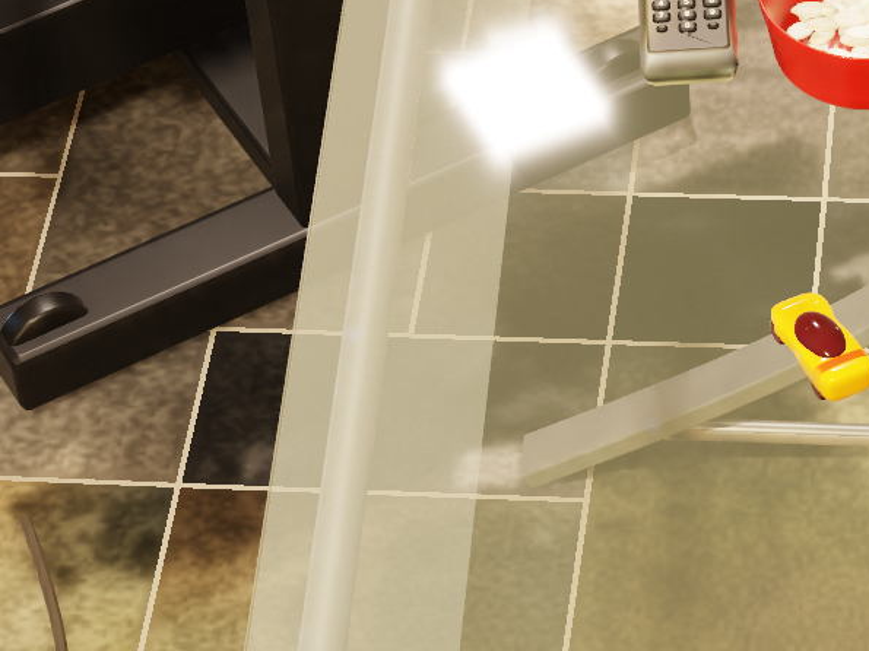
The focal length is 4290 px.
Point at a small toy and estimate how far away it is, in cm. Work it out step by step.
Location: (828, 359)
Edges: (799, 363), (845, 329)
Apparent span = sqrt((845 - 799)^2 + (363 - 329)^2) = 57 px
Real span: about 2.9 cm
Distance from the camera = focal length * real span / apparent span = 4290 * 2.9 / 57 = 218.3 cm
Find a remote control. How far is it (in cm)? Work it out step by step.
Location: (707, 38)
Edges: (638, 18), (735, 15)
Apparent span = sqrt((735 - 638)^2 + (18 - 15)^2) = 97 px
Real span: about 5.0 cm
Distance from the camera = focal length * real span / apparent span = 4290 * 5.0 / 97 = 221.1 cm
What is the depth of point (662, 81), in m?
2.165
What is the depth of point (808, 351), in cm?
212.8
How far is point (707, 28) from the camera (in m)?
2.169
